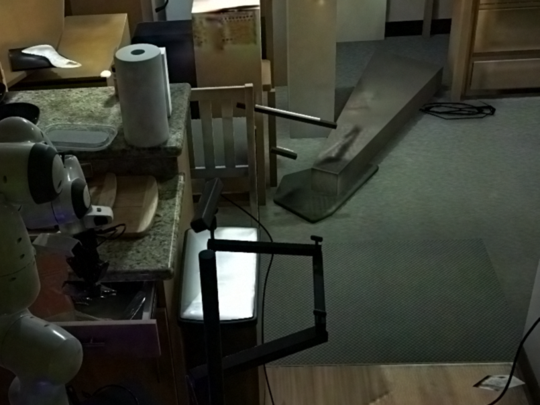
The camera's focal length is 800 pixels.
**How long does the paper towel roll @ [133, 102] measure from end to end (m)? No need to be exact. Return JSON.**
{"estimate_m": 0.3}

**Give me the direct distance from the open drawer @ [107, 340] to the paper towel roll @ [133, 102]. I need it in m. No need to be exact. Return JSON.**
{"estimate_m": 0.7}

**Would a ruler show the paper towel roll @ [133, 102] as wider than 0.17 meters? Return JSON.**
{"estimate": false}

